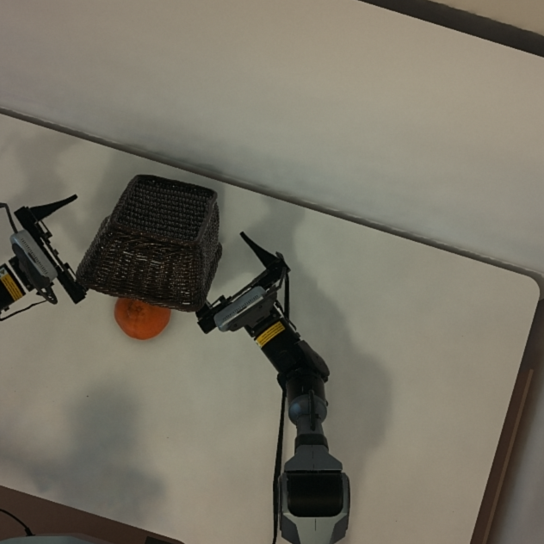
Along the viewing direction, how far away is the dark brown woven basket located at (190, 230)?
In this image, the depth of the dark brown woven basket located at (190, 230) is roughly 2.40 m.

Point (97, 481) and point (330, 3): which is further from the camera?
As for point (97, 481) and point (330, 3), the farther away is point (97, 481).

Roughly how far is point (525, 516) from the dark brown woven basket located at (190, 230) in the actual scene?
The direct distance between point (525, 516) and the dark brown woven basket located at (190, 230) works out to 0.68 m.

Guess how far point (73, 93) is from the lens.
From the viewpoint of this photo, point (73, 93) is 2.39 m away.

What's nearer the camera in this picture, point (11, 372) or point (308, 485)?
In the comparison between point (11, 372) and point (308, 485), the closer to the camera is point (308, 485).

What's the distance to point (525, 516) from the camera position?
In camera coordinates, point (525, 516) has a depth of 2.48 m.

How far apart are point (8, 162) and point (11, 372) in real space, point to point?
The 3D distance between point (8, 162) and point (11, 372) comes to 0.35 m.

